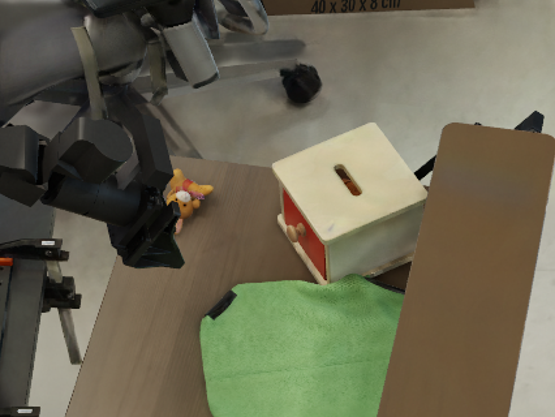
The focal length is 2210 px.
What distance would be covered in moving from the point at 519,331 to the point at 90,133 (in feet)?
1.82

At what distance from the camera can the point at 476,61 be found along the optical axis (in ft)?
13.39

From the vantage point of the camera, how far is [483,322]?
2601 mm

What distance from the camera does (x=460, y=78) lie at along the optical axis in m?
4.05

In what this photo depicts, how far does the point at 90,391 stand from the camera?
272.4 cm

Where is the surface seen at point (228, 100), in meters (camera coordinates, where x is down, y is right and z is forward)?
(-0.196, -0.089, 4.044)

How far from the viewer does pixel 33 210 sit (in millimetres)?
2882

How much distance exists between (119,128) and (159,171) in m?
0.07

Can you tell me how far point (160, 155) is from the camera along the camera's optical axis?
2507 mm

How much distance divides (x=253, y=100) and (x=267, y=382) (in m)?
1.39

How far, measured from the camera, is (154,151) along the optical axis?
8.216ft

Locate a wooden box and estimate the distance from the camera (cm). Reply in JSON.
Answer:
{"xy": [318, 201], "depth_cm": 276.4}

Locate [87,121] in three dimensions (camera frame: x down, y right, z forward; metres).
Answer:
(-0.096, -0.211, 2.474)

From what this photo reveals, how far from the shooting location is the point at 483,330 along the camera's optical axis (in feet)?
8.51
